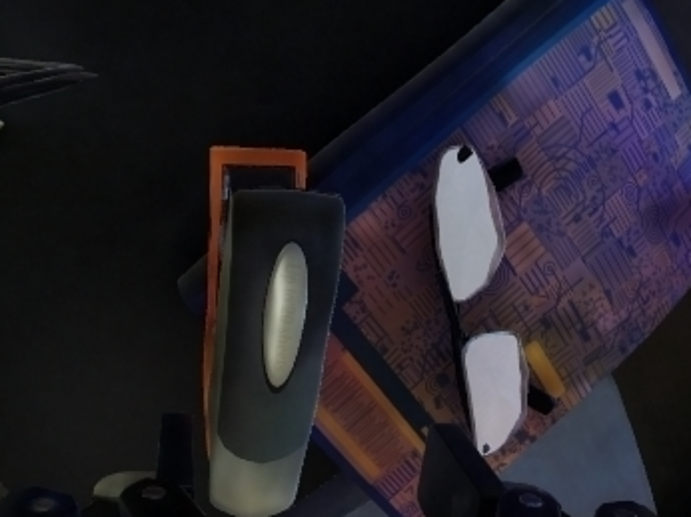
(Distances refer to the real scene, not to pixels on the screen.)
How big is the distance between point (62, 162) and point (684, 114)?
11.01 inches

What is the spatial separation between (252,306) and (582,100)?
0.598 ft

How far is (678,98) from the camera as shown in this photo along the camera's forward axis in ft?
1.027

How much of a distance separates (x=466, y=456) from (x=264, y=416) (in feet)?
0.258

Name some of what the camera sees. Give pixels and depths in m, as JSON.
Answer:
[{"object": "eyeglasses", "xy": [482, 370], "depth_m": 0.293}, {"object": "stapler", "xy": [252, 358], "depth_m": 0.204}]

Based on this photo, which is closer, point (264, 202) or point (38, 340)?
point (264, 202)

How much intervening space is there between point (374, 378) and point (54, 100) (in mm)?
178

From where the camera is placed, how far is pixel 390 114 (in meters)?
0.281

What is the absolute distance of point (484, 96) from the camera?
28.6 centimetres

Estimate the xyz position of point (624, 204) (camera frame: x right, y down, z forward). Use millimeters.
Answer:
(125, -27, 313)

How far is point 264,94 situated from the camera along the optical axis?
31.3 cm

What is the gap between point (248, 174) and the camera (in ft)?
0.846

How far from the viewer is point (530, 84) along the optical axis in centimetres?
29.1

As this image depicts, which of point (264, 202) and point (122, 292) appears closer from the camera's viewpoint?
point (264, 202)

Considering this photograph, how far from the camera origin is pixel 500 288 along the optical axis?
305mm

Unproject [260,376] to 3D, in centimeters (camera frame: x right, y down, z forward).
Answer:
(-2.4, 3.4, 20.7)

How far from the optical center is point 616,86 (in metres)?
0.303
